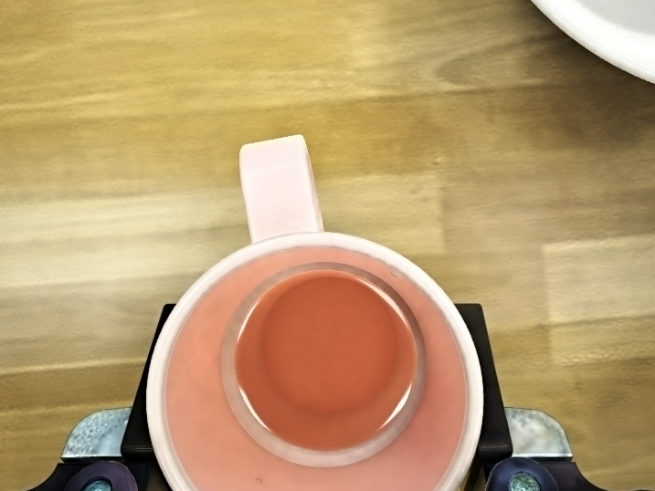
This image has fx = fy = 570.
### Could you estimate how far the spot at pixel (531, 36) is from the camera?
19 cm

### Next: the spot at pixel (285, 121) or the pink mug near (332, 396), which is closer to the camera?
the pink mug near (332, 396)

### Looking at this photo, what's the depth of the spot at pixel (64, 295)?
19 cm

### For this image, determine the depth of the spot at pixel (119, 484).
10 cm

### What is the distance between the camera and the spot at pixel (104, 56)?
19 cm

